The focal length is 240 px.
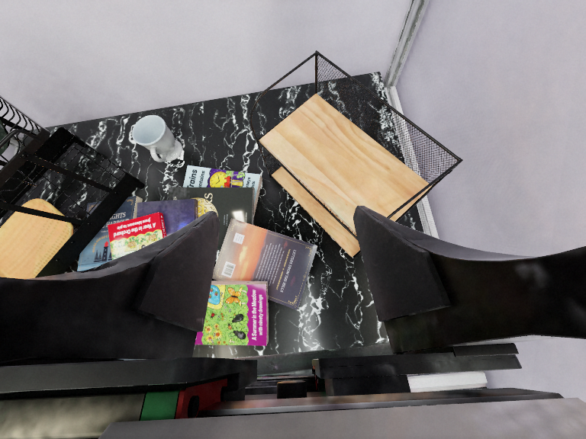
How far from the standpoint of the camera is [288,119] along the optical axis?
0.465 meters

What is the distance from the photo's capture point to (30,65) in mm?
573

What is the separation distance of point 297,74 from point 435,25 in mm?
346

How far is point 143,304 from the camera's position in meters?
0.073

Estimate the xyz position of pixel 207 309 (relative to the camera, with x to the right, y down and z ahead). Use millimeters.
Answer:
(-180, 192, 499)

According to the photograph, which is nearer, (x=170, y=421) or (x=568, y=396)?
(x=170, y=421)

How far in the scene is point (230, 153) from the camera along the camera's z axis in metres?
0.652

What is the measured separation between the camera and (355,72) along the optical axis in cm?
71.0

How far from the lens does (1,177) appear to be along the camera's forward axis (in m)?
0.399

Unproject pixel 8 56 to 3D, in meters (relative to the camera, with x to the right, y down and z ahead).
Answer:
(-0.663, -0.381, 0.548)

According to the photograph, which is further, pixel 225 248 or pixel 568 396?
pixel 225 248

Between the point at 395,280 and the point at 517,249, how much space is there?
423mm

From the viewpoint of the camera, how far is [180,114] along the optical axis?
0.707 metres

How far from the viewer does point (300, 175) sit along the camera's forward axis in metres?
0.429

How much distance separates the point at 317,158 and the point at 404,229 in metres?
0.355

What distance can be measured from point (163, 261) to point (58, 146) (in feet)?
2.860

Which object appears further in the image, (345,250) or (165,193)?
(165,193)
